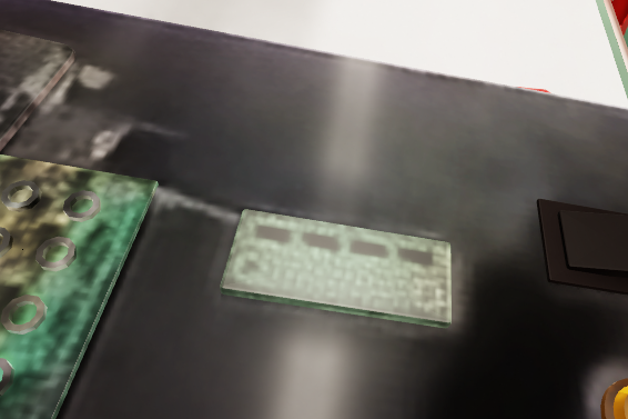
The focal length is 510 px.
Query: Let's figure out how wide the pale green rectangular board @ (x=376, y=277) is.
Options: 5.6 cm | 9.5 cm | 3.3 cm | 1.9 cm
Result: 1.9 cm
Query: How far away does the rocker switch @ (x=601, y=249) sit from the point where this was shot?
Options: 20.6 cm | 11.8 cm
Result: 11.8 cm
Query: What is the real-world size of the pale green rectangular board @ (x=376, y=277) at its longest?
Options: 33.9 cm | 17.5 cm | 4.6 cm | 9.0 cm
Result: 4.6 cm
